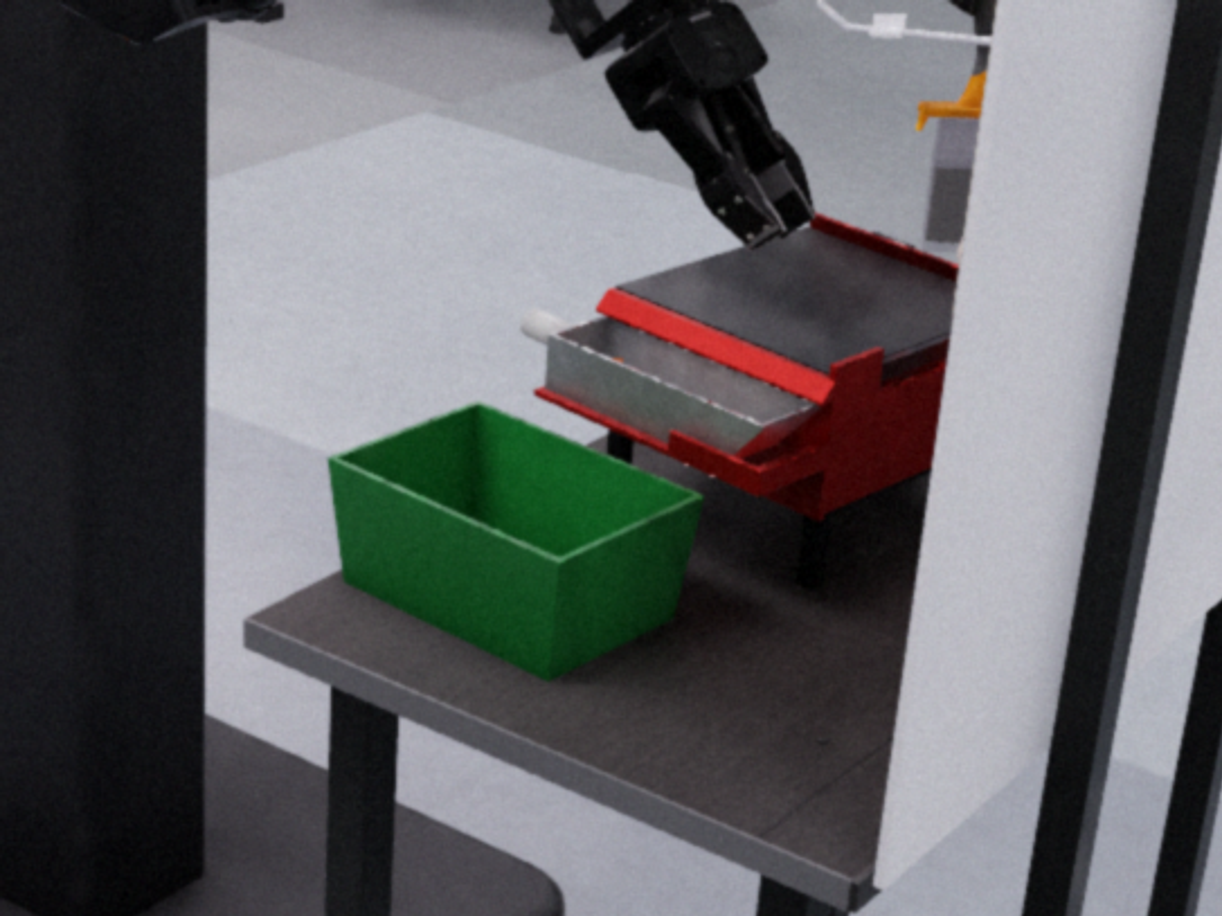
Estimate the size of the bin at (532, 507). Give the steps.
Real span ≈ 21.4 cm
Edge pixels: (328, 463), (674, 608)
Span in pixels = sqrt((674 - 328)^2 + (608 - 463)^2) = 375 px
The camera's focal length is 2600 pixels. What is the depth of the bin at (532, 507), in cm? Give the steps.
Depth = focal length * real span / span in pixels = 2600 * 21.4 / 375 = 148.4 cm
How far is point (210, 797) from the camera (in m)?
2.479
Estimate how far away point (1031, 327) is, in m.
1.226
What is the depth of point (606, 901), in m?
2.755
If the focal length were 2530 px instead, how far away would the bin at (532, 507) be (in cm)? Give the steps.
Depth = focal length * real span / span in pixels = 2530 * 21.4 / 375 = 144.4 cm
